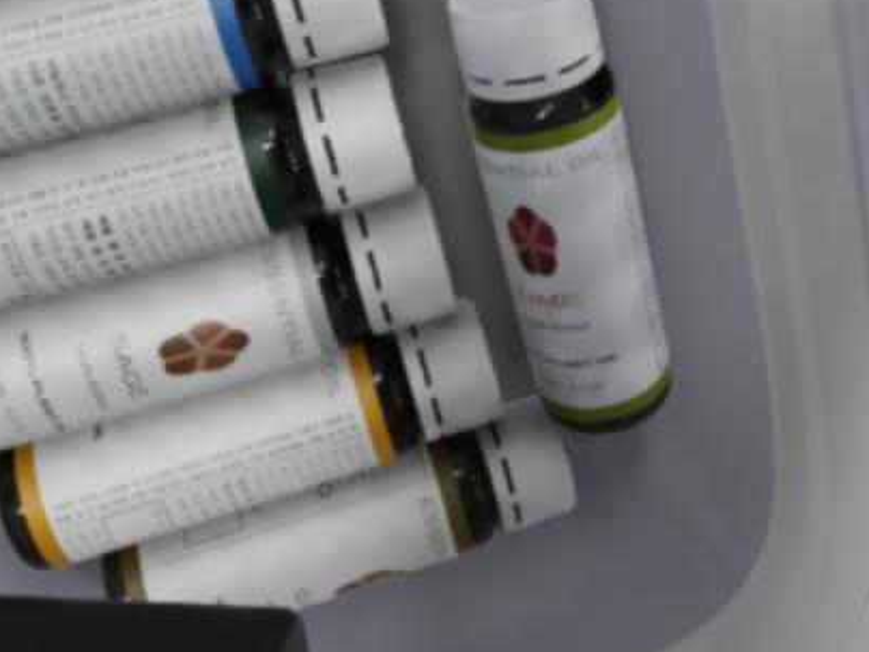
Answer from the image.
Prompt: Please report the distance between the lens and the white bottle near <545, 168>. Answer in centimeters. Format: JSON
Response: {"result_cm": 19.4}

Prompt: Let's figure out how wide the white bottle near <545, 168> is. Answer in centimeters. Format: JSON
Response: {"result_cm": 2.3}

